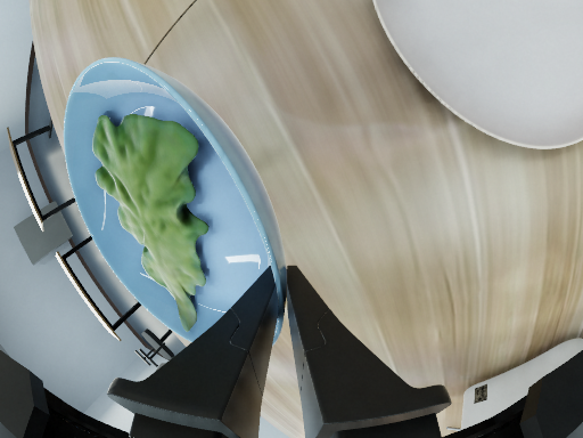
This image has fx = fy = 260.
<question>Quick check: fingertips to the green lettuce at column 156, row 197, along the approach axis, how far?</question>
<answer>36 millimeters.</answer>
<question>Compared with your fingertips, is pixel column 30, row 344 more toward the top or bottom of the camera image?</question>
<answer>Bottom.</answer>
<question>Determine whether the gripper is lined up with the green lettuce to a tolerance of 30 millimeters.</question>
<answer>No.</answer>
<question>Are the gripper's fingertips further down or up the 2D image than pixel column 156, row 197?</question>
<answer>Down.</answer>
